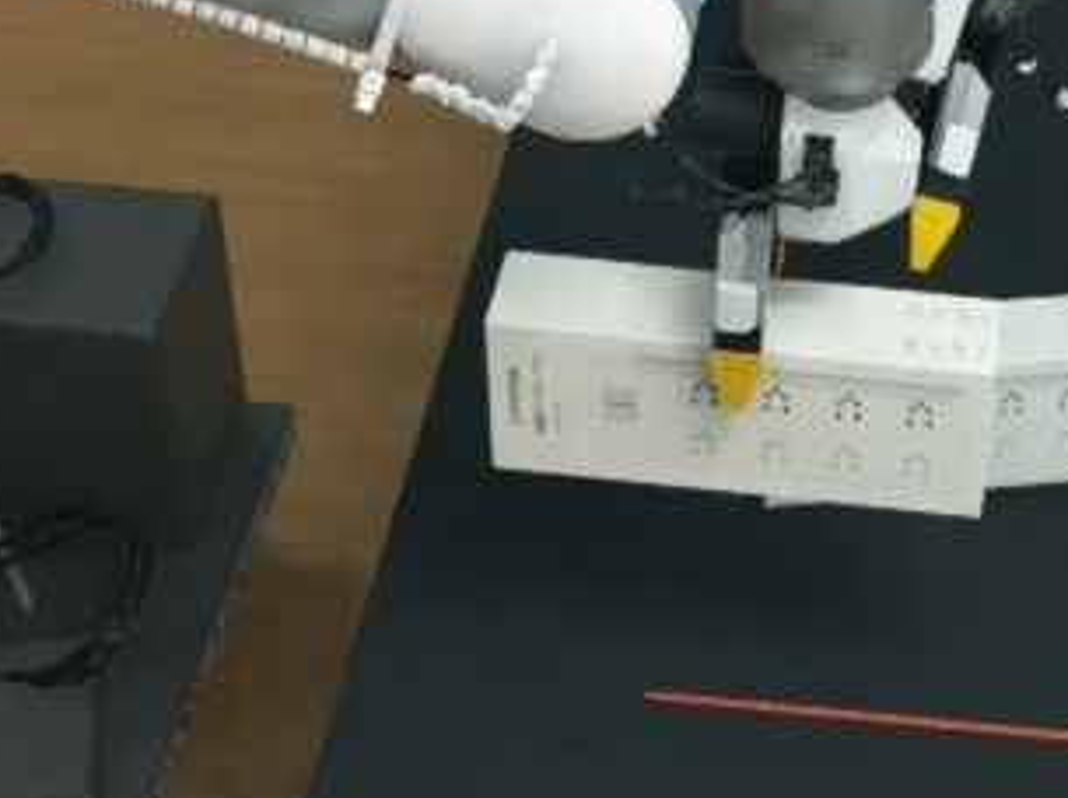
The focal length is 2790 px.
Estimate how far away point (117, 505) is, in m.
2.52
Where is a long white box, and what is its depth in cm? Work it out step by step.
Location: (604, 411)
Edge pixels: (487, 357), (990, 409)
Apparent size = √((990 - 487)² + (409 - 357)²) = 506 px
Actual size ≈ 27.8 cm
Depth = focal length × actual size / apparent size = 2790 × 27.8 / 506 = 153.3 cm
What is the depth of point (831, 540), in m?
1.82
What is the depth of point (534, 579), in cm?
177.9
